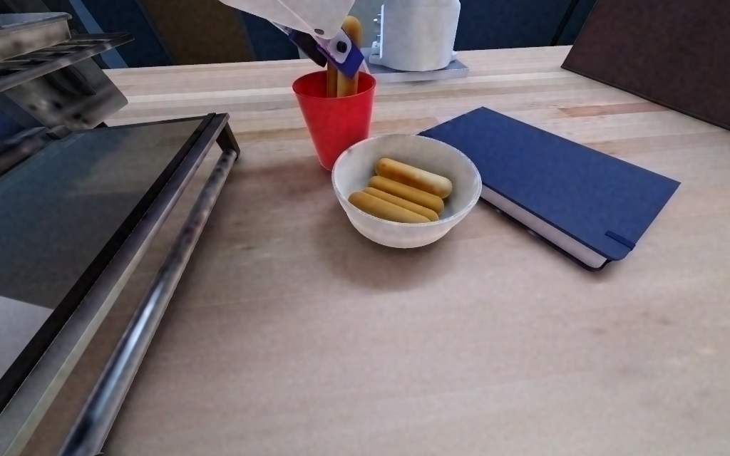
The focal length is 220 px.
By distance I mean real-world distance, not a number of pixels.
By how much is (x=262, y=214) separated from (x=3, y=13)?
0.975ft

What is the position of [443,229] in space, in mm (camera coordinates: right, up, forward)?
(53, -1, 143)

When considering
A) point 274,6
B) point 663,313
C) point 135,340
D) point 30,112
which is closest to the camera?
point 274,6

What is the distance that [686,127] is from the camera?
302 millimetres

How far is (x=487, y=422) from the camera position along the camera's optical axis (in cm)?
11.2

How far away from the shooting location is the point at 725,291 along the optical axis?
154 millimetres

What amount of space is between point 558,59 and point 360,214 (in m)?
0.71

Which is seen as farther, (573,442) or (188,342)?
(188,342)

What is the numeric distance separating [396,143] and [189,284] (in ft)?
0.69

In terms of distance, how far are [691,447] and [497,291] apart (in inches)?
4.00

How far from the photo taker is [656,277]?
16.1 cm

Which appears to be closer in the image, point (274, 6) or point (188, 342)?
point (274, 6)

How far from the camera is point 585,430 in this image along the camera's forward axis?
0.360 ft

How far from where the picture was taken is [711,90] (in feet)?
0.98

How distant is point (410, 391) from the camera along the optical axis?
12.1 cm

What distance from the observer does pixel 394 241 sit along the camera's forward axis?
15.5 cm

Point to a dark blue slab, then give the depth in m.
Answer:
(563, 194), 0.189 m

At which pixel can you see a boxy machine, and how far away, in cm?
[74, 224], 14.2 cm

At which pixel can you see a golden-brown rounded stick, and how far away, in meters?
(413, 179), 0.191 meters

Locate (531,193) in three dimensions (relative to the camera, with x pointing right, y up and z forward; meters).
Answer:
(0.148, 0.031, 0.191)
